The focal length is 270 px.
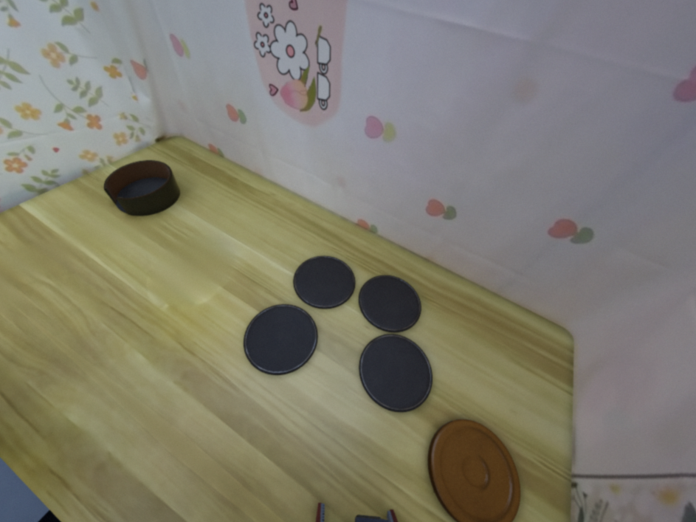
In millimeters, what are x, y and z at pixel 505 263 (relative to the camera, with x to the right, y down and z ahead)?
(270, 4, 470)

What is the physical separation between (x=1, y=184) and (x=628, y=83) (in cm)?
93.4

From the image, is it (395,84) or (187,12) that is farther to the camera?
(187,12)

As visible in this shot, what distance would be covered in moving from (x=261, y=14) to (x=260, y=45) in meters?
0.039

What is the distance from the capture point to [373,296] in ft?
1.566

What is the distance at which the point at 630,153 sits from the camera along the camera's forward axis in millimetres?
292

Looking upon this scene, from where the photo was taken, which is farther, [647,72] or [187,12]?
[187,12]

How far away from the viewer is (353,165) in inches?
18.94

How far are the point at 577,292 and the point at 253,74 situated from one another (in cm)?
65.1

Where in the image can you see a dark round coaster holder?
(147,196)

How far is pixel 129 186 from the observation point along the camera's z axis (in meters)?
0.571

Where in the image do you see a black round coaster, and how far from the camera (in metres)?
(280, 339), 0.414 metres

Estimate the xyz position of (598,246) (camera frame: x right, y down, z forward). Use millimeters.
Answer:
(342, -20, 374)

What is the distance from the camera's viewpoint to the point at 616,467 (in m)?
0.306

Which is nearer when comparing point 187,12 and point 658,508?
point 658,508

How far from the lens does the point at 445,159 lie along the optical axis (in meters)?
0.390

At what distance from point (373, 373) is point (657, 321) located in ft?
1.243

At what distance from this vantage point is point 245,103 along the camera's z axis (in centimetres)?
51.8

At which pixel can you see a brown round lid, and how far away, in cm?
(463, 448), 35.1 cm

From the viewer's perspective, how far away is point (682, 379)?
0.293 meters
